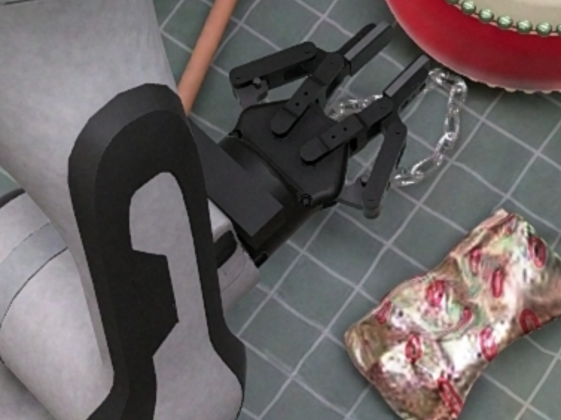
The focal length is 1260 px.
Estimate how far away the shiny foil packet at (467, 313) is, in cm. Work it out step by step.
Real size ≈ 15.1 cm
Edges: (381, 393), (546, 241)
Size in the image = sqrt((546 - 381)^2 + (393 - 241)^2) = 224 px
Distance from the camera = focal length * real size / size in the image = 1260 * 15.1 / 224 = 84.9 cm
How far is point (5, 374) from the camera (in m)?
0.706
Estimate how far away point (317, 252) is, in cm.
90.9
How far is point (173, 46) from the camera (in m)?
0.955
